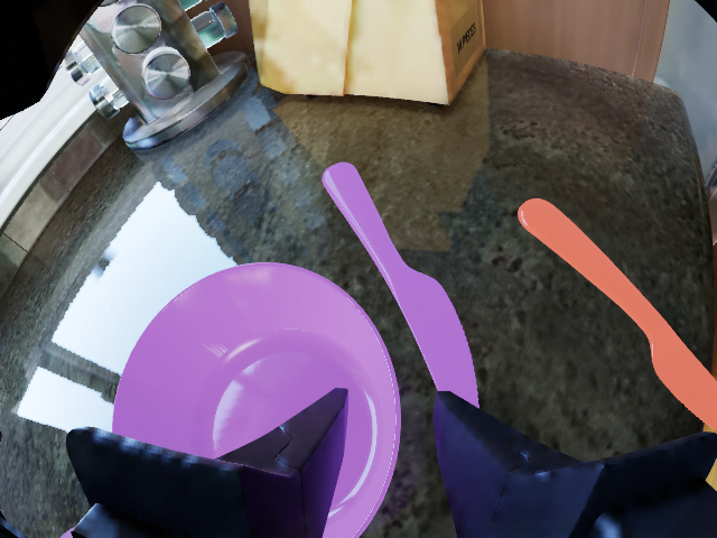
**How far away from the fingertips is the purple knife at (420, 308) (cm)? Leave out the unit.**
6.2

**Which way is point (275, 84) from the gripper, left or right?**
left

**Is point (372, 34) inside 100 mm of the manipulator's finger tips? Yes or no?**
No

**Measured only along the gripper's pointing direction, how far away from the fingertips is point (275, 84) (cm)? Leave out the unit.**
21.0

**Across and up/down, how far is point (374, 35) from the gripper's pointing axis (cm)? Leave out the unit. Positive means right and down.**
[-0.5, -18.0]

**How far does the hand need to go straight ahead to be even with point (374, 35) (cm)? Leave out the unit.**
12.8

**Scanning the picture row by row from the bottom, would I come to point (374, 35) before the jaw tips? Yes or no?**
No

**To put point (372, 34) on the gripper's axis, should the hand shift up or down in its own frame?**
up

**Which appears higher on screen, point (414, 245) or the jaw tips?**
Point (414, 245)

